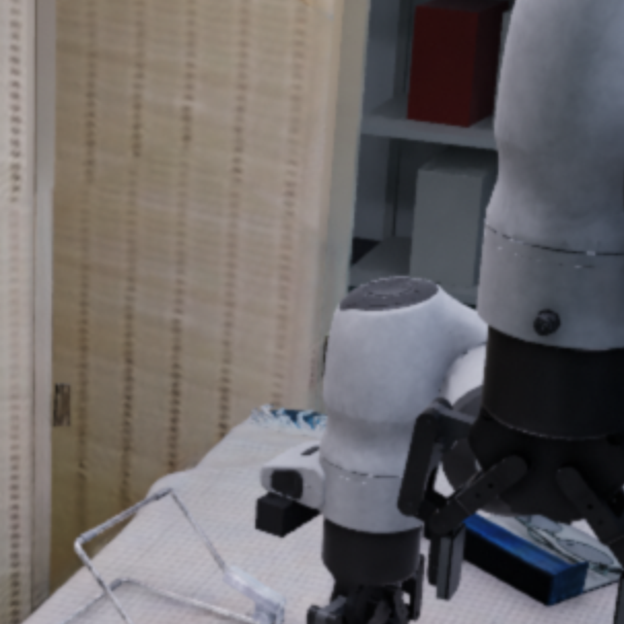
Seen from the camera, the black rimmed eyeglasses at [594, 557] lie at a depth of 5.3 ft.
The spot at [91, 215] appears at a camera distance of 6.8 ft.
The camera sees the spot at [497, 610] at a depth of 5.0 ft.
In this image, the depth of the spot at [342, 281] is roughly 6.5 ft.
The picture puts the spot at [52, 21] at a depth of 5.0 ft.
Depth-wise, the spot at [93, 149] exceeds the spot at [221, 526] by 1.3 ft.
